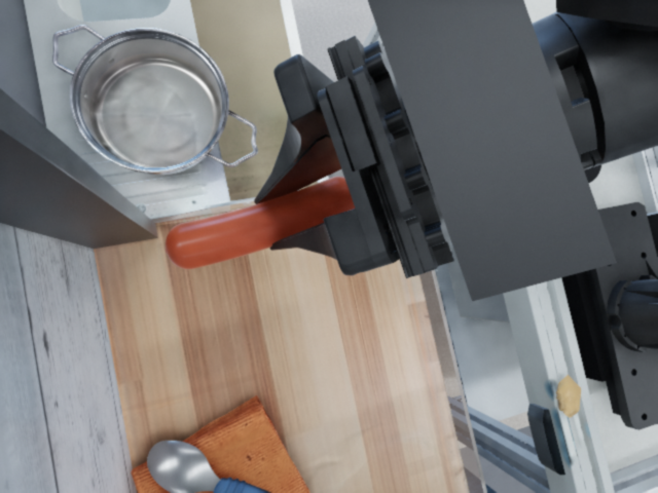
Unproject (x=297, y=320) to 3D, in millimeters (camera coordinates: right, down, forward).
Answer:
(-25, 58, 341)

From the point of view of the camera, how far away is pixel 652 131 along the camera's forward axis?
139mm

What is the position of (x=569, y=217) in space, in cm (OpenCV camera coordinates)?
(4.2, -0.5, 7.7)

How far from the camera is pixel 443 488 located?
0.354 metres

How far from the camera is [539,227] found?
0.258 ft

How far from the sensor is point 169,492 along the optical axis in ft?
0.984

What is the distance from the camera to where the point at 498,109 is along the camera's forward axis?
7.9 centimetres

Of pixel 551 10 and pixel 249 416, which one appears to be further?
pixel 551 10

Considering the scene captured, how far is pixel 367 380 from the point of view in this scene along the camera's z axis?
34.9 centimetres

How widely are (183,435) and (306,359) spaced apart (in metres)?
0.104

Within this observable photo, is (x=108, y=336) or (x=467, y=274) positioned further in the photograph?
(x=108, y=336)

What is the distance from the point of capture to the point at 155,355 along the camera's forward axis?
0.317 meters

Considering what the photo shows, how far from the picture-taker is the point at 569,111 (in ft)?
0.449

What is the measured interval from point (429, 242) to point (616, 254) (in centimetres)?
34.7

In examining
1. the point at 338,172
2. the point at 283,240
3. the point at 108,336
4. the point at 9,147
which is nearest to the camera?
the point at 9,147

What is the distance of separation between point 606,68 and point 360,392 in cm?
28.1

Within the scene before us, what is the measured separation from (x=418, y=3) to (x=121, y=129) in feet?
0.915
